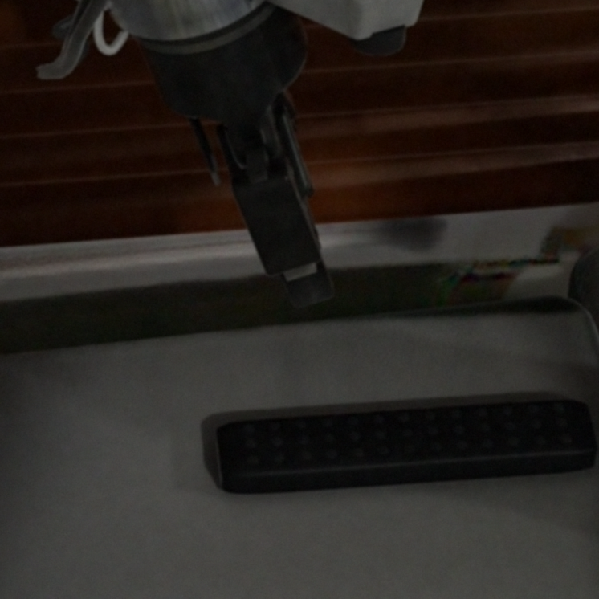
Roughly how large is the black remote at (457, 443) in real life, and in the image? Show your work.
Actual span ≈ 20.3 cm
Opposite edges: (217, 459), (594, 434)
Apparent span = sqrt((594 - 217)^2 + (459 - 434)^2) = 378 px
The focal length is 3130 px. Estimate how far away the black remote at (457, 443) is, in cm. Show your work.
Distance = focal length * actual span / apparent span = 3130 * 20.3 / 378 = 168.1 cm
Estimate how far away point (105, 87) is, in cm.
169.0
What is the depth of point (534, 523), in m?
1.656
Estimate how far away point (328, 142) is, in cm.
173.2
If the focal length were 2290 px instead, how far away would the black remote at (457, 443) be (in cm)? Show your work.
Distance = focal length * actual span / apparent span = 2290 * 20.3 / 378 = 123.0 cm
